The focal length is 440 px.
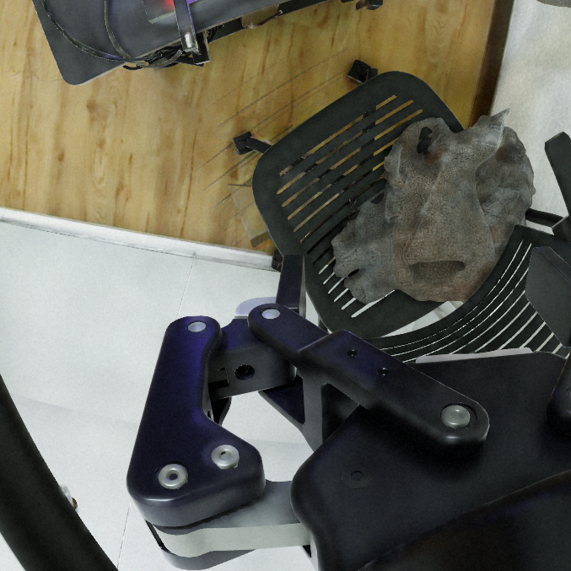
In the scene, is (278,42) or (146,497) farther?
(278,42)

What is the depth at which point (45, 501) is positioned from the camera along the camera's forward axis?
2.0 centimetres

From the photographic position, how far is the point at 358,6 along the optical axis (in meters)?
0.541

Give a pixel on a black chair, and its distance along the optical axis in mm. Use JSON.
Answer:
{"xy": [395, 312], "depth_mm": 906}

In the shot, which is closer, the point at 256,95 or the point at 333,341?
the point at 333,341

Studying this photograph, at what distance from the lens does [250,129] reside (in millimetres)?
1176

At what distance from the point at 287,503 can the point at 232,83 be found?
1208 mm

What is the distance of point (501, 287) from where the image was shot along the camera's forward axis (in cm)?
76.4

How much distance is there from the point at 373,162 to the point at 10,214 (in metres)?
1.137

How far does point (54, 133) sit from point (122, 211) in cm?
32.0

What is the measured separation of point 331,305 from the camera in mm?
883

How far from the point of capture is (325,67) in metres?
1.113

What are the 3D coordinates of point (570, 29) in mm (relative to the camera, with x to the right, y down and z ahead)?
(662, -577, 739)

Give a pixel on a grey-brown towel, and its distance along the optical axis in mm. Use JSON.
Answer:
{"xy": [449, 249], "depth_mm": 745}

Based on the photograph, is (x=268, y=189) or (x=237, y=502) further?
(x=268, y=189)

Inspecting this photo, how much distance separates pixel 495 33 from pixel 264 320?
1.355 metres

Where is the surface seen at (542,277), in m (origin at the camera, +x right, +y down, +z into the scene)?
(0.091, -0.001, 0.138)

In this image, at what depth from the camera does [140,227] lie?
1.277m

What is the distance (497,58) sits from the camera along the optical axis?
1.044 meters

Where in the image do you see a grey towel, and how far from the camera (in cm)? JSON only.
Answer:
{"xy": [360, 234], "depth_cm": 82.3}
